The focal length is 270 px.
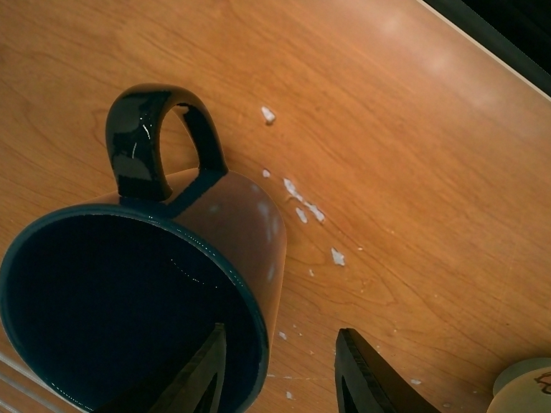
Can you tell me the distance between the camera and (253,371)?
3.67 inches

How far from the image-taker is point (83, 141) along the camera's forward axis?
163 millimetres

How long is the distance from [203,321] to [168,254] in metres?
0.05

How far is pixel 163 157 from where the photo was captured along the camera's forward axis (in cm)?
15.8

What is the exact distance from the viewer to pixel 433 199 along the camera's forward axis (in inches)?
5.56

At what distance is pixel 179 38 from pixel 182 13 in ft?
0.04

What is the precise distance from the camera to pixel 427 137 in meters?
0.13

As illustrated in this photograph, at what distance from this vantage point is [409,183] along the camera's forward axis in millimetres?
141

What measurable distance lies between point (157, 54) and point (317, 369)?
22.2cm

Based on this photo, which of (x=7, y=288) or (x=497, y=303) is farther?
(x=497, y=303)

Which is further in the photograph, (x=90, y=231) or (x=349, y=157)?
(x=349, y=157)

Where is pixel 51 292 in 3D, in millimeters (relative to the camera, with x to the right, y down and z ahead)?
(-84, 33, 105)

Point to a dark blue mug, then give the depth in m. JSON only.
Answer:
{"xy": [61, 312], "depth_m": 0.108}

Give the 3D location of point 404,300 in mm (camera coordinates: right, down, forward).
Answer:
(81, 58, 163)

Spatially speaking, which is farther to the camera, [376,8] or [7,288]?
[376,8]

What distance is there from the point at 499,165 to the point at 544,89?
0.141ft

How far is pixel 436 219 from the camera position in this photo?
144 millimetres

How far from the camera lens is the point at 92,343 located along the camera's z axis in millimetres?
115
